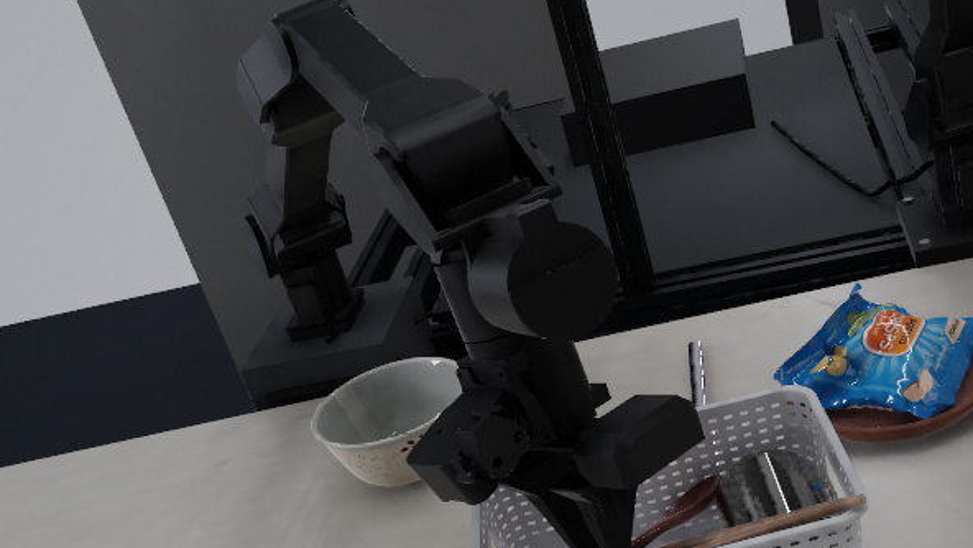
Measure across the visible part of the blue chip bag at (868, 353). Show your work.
Physical size ≈ 10.6 cm
Opposite edges: (811, 337), (961, 381)
Size in the image = √((961 − 811)² + (381 − 337)²) = 156 px
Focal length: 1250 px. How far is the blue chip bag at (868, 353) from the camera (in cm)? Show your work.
Depth = focal length × physical size / size in the image = 1250 × 10.6 / 156 = 84.9 cm
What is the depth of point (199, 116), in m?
2.39
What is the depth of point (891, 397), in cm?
84.1
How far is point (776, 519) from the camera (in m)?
0.68
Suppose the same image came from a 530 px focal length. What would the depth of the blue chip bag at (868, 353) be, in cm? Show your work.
Depth = focal length × physical size / size in the image = 530 × 10.6 / 156 = 36.0 cm
